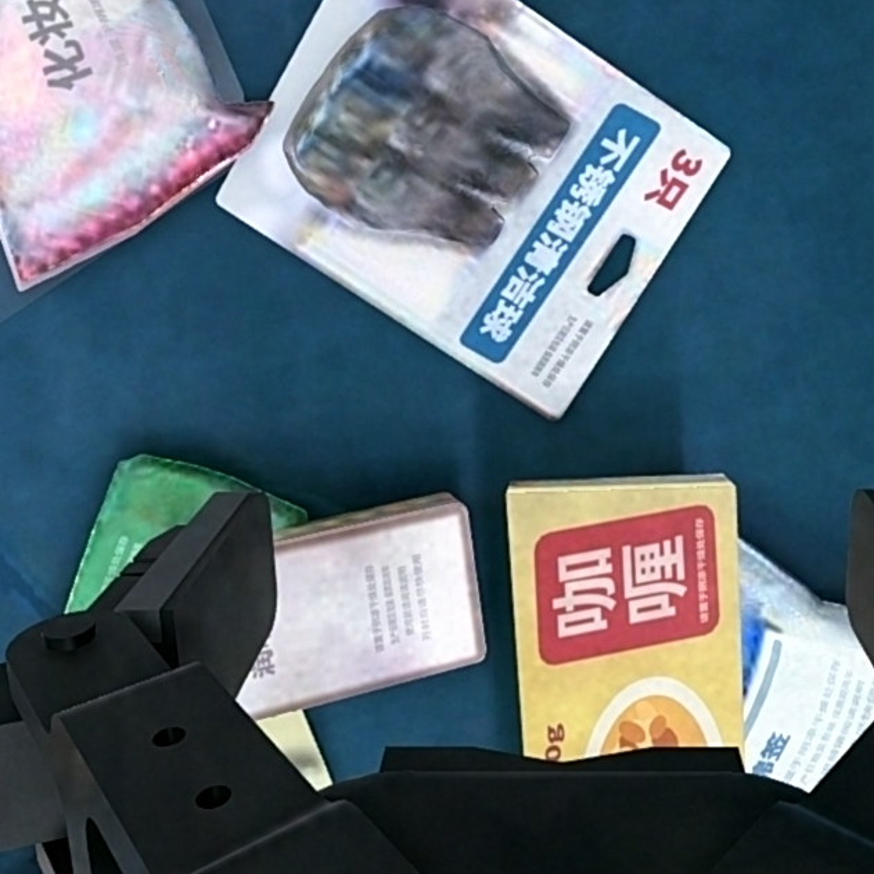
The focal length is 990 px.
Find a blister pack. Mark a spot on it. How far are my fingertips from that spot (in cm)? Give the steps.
Where the fingertips would meet: pixel (558, 532), depth: about 15.2 cm
Blister pack: pixel (409, 171), depth: about 36.8 cm
Ahead = object depth - fingertip depth = 36.8 - 15.2 = 21.6 cm
Right of the fingertips: about -5.0 cm
Down from the fingertips: about -9.3 cm
Total distance = sqrt(ahead^2 + right^2 + down^2) = sqrt(21.6^2 + (-5.0)^2 + (-9.3)^2) = 24.0 cm
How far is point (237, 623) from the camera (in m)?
0.131
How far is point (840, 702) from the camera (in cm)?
36.0
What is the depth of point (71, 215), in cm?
37.5
